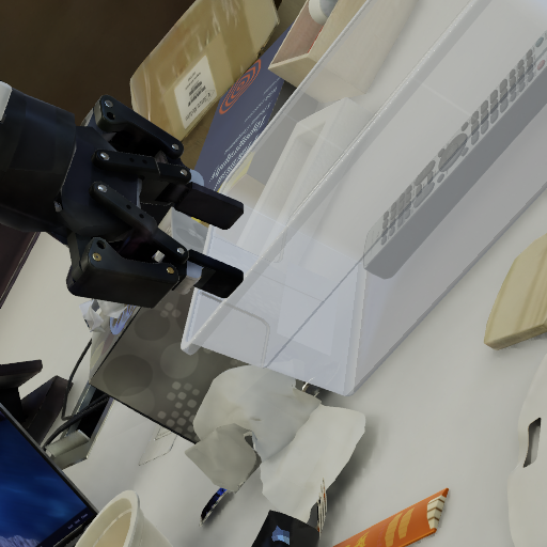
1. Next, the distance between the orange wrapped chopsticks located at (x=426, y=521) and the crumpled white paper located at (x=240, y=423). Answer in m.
0.25 m.
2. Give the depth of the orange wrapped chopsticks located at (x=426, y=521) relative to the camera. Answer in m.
0.93 m.
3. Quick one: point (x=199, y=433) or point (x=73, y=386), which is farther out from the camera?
Point (x=73, y=386).
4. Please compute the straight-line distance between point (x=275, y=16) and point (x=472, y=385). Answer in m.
0.88 m.
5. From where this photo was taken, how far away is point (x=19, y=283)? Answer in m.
2.82 m.
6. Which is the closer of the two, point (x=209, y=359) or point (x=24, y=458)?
Point (x=209, y=359).
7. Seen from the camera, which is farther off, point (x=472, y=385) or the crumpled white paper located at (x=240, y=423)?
The crumpled white paper located at (x=240, y=423).
